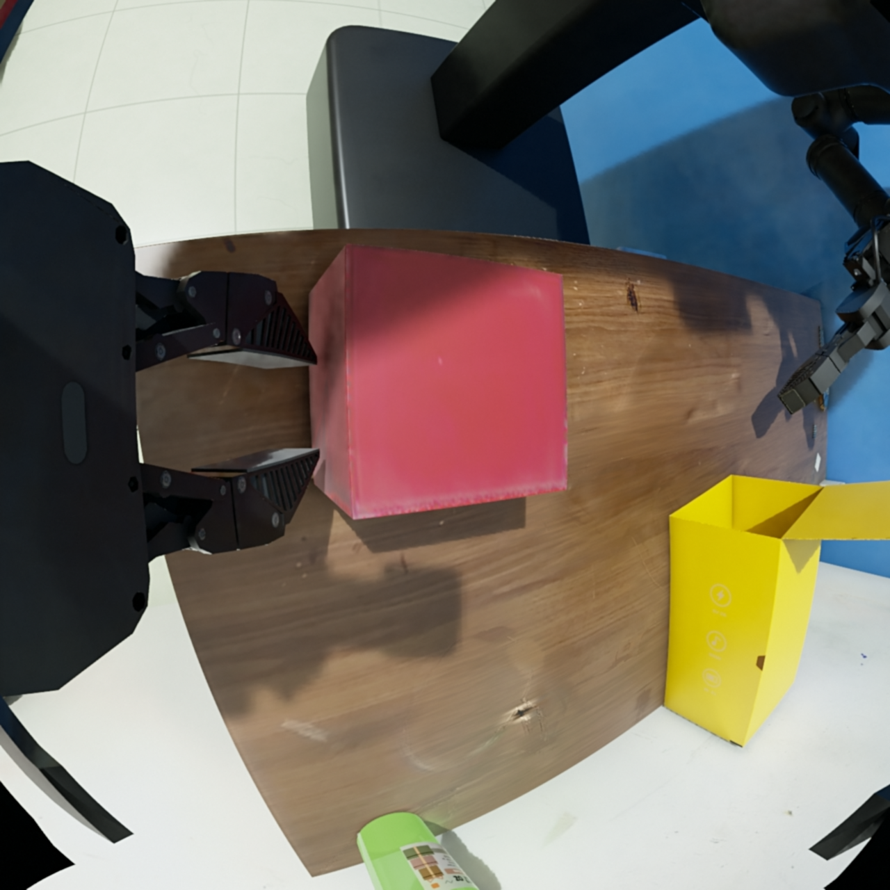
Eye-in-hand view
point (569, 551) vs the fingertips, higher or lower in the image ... lower
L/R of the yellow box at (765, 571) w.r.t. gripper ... right
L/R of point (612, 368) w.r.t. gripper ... right
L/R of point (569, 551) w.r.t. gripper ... right
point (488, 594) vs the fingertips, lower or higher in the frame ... lower
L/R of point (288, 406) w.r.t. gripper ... left
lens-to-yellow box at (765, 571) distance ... 30.8 cm
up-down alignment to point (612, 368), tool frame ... 3.1 cm up
